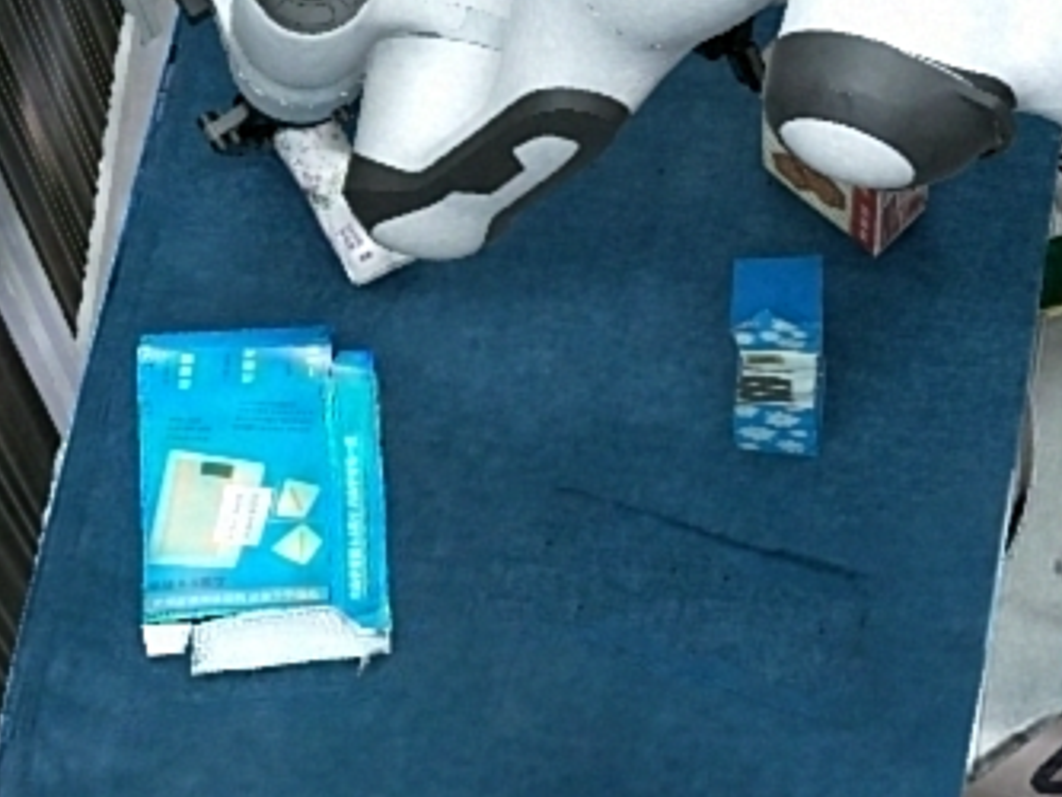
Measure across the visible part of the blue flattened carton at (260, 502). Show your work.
Actual size: about 15.5 cm
Edge pixels: (144, 505), (382, 499)
Size in the image = sqrt((382 - 144)^2 + (505 - 499)^2) = 238 px
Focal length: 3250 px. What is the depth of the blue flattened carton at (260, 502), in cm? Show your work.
Distance from the camera = focal length * actual size / size in the image = 3250 * 15.5 / 238 = 211.7 cm
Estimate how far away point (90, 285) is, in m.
2.826
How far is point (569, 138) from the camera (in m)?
1.709
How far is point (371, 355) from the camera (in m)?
2.121
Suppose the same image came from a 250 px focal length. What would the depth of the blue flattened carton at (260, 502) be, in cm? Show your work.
Distance from the camera = focal length * actual size / size in the image = 250 * 15.5 / 238 = 16.3 cm
